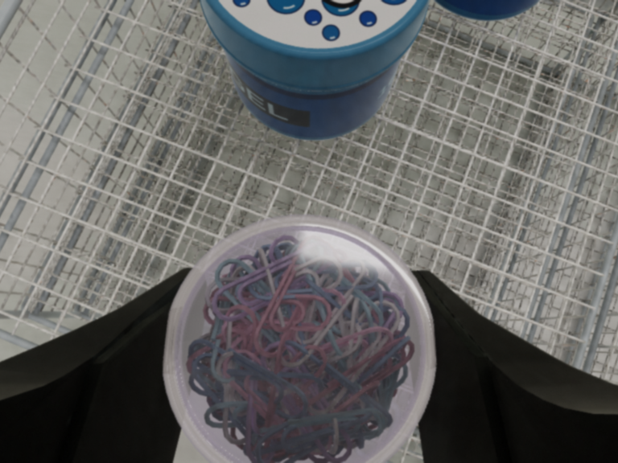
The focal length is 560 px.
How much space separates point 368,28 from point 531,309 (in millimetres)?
171

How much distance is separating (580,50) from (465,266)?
0.17m

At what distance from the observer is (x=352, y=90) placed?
168 millimetres

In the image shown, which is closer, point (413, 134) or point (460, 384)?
point (460, 384)

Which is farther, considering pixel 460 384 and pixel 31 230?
pixel 31 230

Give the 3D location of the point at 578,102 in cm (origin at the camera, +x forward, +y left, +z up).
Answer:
(43.4, -21.6, 10.3)

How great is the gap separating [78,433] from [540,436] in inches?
2.42

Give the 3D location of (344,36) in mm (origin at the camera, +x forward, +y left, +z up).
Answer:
(141, -9, 49)

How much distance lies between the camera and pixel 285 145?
426mm

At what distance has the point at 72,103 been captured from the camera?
0.21 meters

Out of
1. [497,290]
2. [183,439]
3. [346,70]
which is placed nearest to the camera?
[346,70]

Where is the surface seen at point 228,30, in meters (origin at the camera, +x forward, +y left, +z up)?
(0.145, 0.021, 0.052)

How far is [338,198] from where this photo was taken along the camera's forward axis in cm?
41.9

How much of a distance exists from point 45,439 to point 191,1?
0.25m

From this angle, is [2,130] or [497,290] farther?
[2,130]

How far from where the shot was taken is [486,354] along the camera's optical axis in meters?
0.09

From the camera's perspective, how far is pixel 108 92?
0.43 m

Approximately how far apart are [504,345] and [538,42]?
0.42 metres

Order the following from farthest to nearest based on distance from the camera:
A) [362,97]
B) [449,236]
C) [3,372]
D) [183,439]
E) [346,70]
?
[449,236]
[183,439]
[362,97]
[346,70]
[3,372]

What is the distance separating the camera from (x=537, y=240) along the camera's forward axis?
413 mm

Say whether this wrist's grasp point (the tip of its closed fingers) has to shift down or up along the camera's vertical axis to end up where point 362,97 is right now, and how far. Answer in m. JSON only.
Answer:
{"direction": "up", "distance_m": 0.049}

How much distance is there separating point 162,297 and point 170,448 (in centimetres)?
3.5

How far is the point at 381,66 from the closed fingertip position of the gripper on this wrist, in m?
0.06

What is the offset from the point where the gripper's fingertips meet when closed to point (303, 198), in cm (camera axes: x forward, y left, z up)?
(27.8, 0.3, 3.1)

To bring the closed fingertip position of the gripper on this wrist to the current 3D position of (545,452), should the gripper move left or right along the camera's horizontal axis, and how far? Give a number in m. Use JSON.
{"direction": "right", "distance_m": 0.029}

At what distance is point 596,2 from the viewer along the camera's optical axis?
0.46 meters

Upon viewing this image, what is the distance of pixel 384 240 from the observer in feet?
1.35
